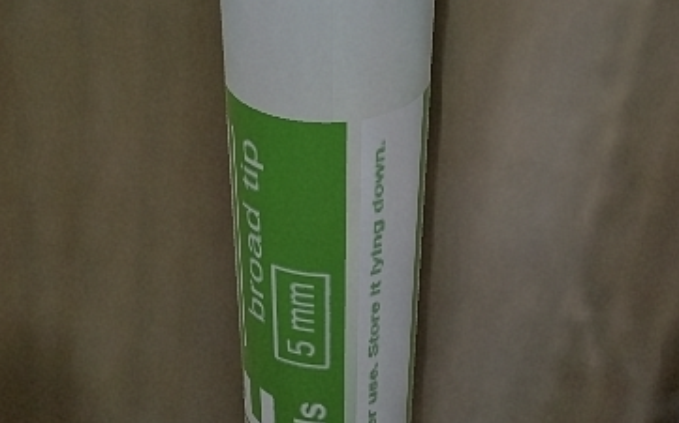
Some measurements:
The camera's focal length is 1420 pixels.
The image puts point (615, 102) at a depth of 14 centimeters.
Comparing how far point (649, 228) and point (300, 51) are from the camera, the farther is point (649, 228).
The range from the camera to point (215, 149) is 14 centimeters.
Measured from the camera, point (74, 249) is 14 centimeters away.
